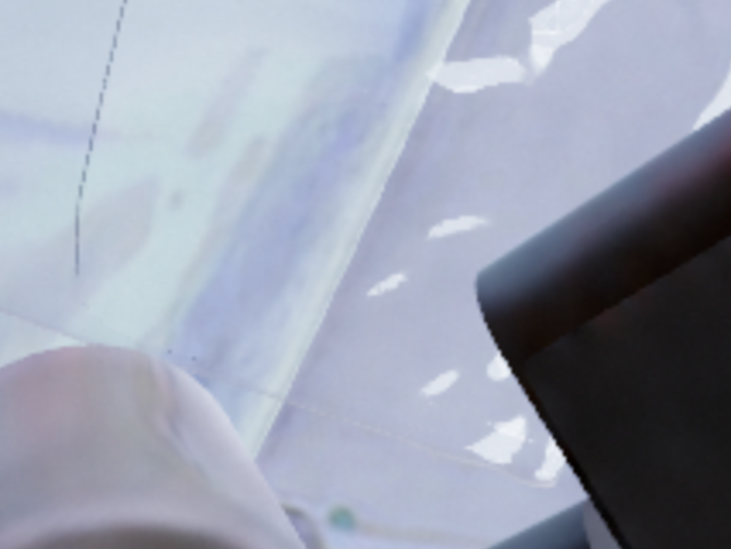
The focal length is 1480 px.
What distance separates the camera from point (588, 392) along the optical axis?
10.7 cm

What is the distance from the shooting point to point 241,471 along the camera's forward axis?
13.0 centimetres

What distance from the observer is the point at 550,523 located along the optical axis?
13.0 cm

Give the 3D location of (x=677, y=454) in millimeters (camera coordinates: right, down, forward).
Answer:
(21, 12, 105)

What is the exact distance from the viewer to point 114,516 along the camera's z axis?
0.112 meters

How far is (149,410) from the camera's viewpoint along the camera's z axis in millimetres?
133

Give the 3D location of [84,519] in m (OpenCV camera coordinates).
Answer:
(-0.022, 0.019, 0.112)

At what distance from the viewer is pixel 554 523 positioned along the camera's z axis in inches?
5.12

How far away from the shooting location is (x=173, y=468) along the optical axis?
0.122 meters

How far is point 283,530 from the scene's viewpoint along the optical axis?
124 mm

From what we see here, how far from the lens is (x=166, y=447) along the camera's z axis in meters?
0.126
